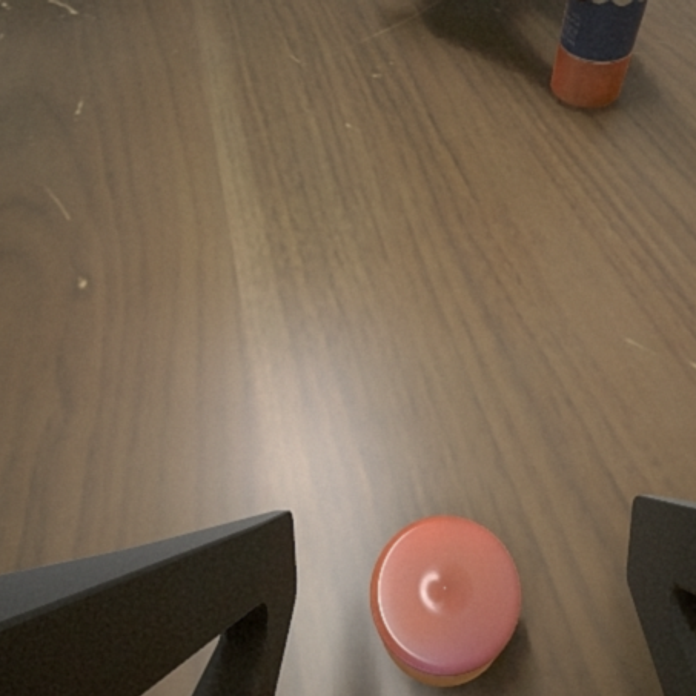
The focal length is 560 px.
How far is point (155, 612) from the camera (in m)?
0.04
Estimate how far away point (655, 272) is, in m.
0.17
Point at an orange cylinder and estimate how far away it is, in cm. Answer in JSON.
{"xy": [452, 590], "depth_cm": 9.7}
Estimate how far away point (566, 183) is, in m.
0.19
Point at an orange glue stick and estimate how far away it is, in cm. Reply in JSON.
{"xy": [586, 72], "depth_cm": 20.0}
